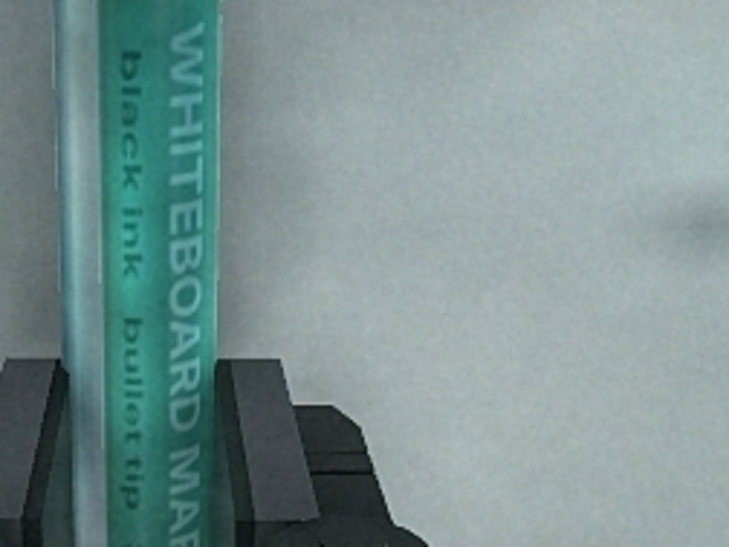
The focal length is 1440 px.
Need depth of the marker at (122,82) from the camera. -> 12.4 cm
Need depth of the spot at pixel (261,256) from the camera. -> 16.4 cm
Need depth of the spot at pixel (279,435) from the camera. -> 12.5 cm
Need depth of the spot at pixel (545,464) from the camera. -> 17.6 cm
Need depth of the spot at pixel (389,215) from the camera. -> 16.4 cm
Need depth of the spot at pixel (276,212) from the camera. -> 16.2 cm
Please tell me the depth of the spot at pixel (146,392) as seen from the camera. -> 13.3 cm
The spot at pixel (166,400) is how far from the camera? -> 13.4 cm
